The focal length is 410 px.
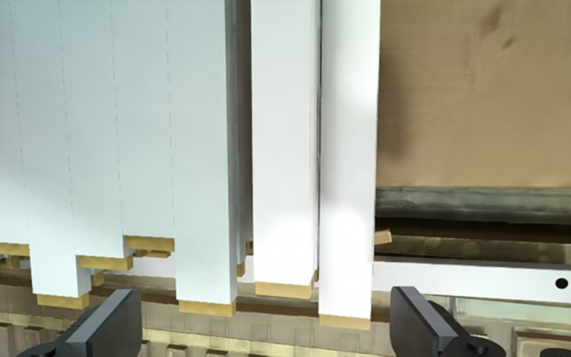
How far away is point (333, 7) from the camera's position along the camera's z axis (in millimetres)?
164

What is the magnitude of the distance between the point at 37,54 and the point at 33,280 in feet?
0.33

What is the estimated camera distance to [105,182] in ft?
0.58

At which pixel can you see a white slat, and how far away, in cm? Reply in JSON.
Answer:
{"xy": [336, 297], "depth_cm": 17.9}

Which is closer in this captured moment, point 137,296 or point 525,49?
point 137,296

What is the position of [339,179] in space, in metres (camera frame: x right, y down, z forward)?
(0.023, 0.000, 0.172)

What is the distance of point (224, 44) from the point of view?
0.515 ft

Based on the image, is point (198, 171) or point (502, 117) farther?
point (502, 117)

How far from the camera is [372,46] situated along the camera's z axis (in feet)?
0.54

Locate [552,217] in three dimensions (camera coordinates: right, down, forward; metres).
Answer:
(0.216, 0.032, 0.332)

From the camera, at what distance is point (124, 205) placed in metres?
0.17

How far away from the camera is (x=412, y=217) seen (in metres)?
0.36

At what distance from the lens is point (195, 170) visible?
0.17m

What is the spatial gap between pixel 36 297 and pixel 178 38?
18.10 inches

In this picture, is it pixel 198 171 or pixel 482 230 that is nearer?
pixel 198 171

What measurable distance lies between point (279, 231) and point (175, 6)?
0.317 ft

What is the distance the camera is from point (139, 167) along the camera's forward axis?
17.1 centimetres

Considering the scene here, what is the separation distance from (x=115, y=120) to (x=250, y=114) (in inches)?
2.28
